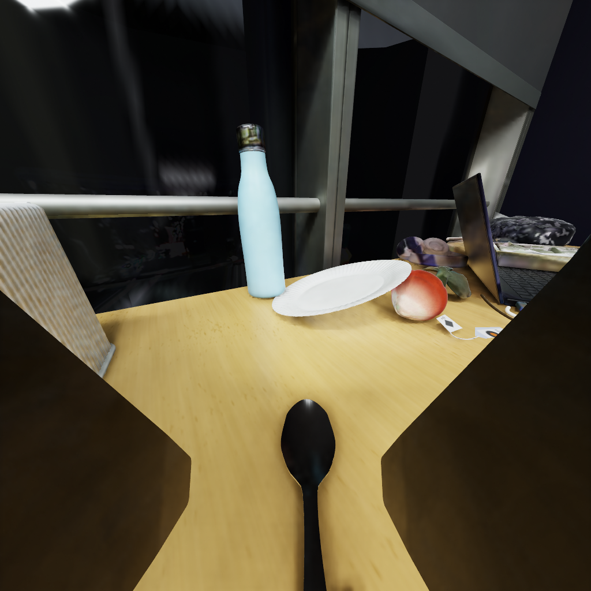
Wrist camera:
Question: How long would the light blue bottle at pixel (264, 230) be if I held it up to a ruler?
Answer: 22.6 centimeters

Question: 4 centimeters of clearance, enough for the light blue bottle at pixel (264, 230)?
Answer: No

